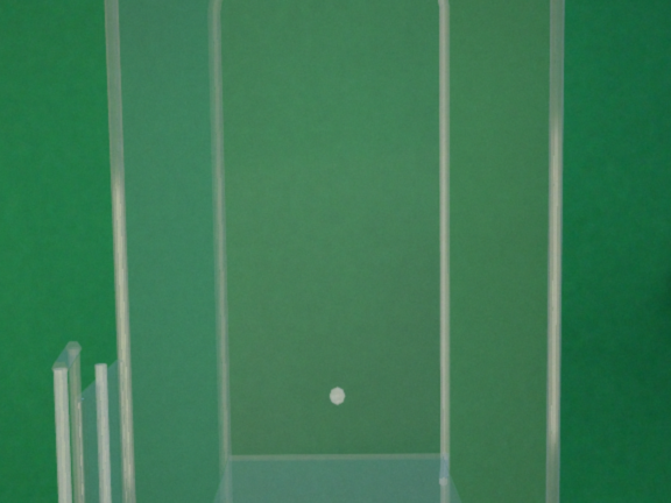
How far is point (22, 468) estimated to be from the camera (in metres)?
0.183

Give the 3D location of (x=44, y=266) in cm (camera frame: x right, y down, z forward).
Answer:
(-5.8, 0.3, 17.9)

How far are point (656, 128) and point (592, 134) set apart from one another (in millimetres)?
13

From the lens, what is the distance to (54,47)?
17.5 cm

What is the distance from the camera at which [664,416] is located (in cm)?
18.7

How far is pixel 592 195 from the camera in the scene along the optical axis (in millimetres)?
182

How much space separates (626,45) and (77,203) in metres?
0.112

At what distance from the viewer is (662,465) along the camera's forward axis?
18.8 cm

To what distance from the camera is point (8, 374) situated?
181 millimetres

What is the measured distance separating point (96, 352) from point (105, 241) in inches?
0.88

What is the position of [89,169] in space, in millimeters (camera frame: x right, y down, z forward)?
(-49, -16, 178)

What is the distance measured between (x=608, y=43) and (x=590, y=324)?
0.055 metres

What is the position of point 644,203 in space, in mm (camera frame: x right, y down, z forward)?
(61, -10, 182)

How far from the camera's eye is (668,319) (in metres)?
0.185

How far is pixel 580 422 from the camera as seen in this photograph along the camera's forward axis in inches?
7.33

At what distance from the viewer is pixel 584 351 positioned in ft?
0.606

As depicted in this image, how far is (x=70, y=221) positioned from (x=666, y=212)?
11.8cm
